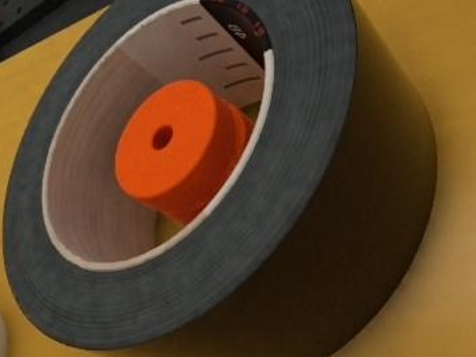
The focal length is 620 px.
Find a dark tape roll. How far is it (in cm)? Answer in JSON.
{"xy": [311, 233], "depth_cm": 12.4}
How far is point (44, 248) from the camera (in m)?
0.170
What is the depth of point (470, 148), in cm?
15.5
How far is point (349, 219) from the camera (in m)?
0.129
